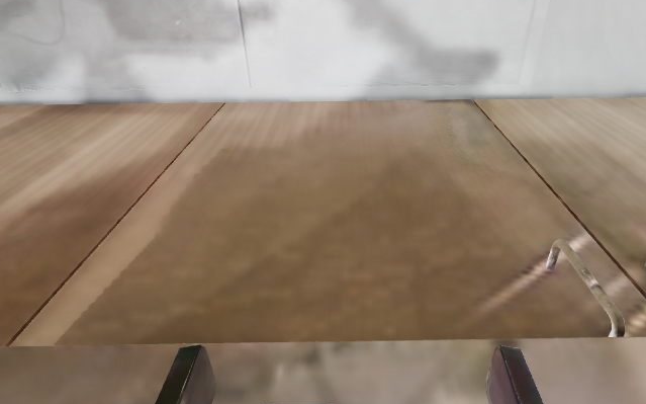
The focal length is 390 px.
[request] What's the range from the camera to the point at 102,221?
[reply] 46.4 centimetres
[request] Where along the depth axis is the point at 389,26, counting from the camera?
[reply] 80.7 centimetres
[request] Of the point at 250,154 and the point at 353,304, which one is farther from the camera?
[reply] The point at 250,154
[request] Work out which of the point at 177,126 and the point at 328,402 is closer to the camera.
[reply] The point at 328,402
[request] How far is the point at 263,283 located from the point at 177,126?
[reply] 46.3 centimetres
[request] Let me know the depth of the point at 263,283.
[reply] 36.1 centimetres
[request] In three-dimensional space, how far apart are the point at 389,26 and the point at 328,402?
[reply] 79.8 centimetres
